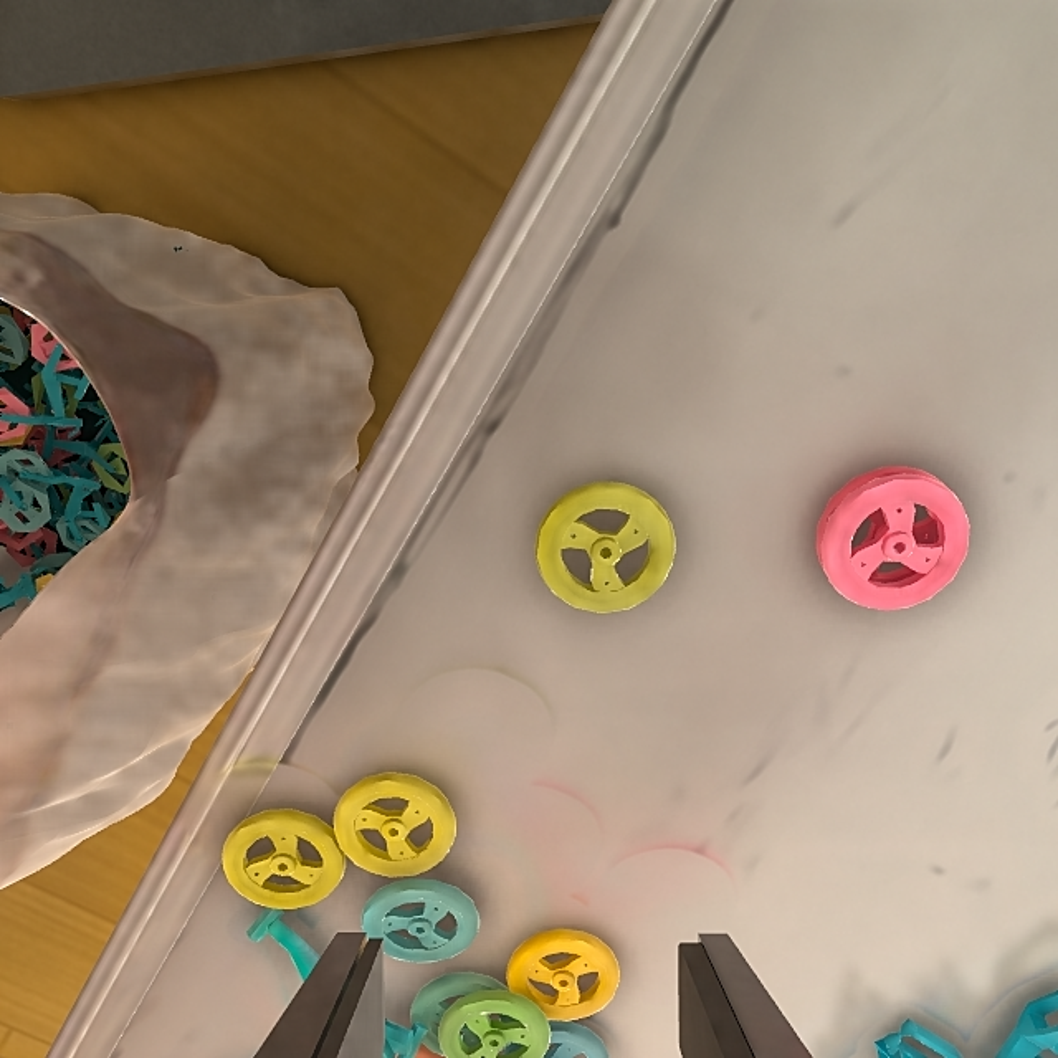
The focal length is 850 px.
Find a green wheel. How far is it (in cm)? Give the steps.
Position in the image: (483, 1025)
Opposite edges: (439, 1024), (548, 1024)
Size in the image = 548 - 439 = 109 px
Real size ≈ 2.9 cm
Depth = focal length × real size / size in the image = 850 × 2.9 / 109 = 22.6 cm
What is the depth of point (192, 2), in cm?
54.1
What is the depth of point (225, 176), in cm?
60.2
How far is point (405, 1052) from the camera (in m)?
0.227
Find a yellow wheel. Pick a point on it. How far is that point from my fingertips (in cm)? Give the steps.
Where the fingertips would meet: pixel (532, 992), depth ≈ 11.6 cm
Yellow wheel: pixel (361, 852), depth ≈ 21.4 cm
Ahead = object depth - fingertip depth = 21.4 - 11.6 = 9.8 cm
Right of the fingertips ≈ -4.3 cm
Down from the fingertips ≈ 1.8 cm
Distance = √(ahead² + right² + down²) = √(9.8² + (-4.3)² + 1.8²) = 10.9 cm
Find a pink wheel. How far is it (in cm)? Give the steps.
Position in the image: (876, 495)
Opposite edges: (822, 542), (968, 542)
Size in the image = 968 - 822 = 146 px
Real size ≈ 3.0 cm
Depth = focal length × real size / size in the image = 850 × 3.0 / 146 = 17.5 cm
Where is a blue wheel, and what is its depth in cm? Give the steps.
Position in the image: (438, 944)
Opposite edges: (360, 919), (478, 919)
Size in the image = 478 - 360 = 118 px
Real size ≈ 3.0 cm
Depth = focal length × real size / size in the image = 850 × 3.0 / 118 = 21.6 cm
